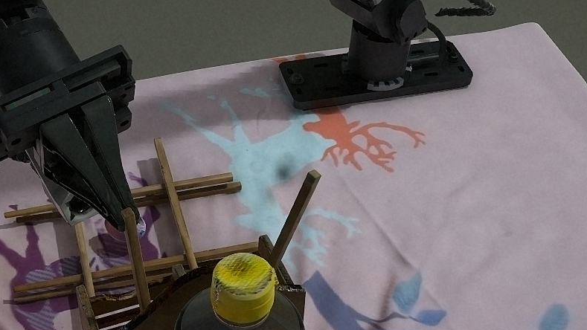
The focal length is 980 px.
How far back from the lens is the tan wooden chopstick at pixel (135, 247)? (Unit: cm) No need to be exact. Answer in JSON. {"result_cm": 61}
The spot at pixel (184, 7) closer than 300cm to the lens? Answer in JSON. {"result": true}
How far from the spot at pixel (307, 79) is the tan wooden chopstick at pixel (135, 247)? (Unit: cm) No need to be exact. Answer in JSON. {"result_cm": 47}
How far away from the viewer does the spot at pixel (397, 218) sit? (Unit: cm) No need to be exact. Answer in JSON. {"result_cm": 92}
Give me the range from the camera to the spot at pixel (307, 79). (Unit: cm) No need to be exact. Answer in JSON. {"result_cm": 104}
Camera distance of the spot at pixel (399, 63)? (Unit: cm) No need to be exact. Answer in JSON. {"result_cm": 102}
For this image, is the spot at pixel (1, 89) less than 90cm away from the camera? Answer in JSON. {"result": true}
